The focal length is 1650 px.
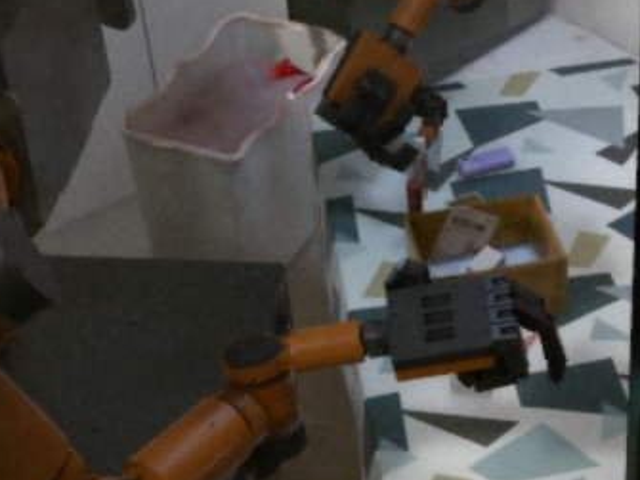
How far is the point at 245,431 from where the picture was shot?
189.9cm

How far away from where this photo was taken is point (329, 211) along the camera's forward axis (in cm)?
257.1

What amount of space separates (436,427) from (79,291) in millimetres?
711

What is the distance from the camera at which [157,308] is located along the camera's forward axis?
8.416 ft

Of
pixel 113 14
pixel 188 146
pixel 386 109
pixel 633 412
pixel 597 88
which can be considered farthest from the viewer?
pixel 188 146

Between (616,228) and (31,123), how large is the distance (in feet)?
3.04

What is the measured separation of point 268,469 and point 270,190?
0.57 metres

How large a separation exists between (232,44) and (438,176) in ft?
2.78

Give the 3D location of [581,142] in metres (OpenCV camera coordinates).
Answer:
(0.420, -0.156, 2.650)

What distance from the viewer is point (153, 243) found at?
3186mm

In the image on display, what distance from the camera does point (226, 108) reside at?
3.12m

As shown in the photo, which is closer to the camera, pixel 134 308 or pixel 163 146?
pixel 134 308

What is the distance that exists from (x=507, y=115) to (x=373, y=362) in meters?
0.62

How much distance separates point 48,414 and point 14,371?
0.12 metres

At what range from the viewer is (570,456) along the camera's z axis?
211.2 cm

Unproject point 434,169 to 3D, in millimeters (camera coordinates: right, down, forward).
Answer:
(182, -113, 2630)

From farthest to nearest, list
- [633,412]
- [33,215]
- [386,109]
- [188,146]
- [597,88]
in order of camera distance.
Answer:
[188,146] → [597,88] → [386,109] → [33,215] → [633,412]

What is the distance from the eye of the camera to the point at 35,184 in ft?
6.68

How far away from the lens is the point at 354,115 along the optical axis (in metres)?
2.46

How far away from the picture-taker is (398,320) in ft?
6.33

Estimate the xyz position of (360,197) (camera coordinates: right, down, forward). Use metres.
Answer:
(0.063, -0.066, 2.589)

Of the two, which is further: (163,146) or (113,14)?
(163,146)

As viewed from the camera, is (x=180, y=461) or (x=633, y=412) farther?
(x=180, y=461)
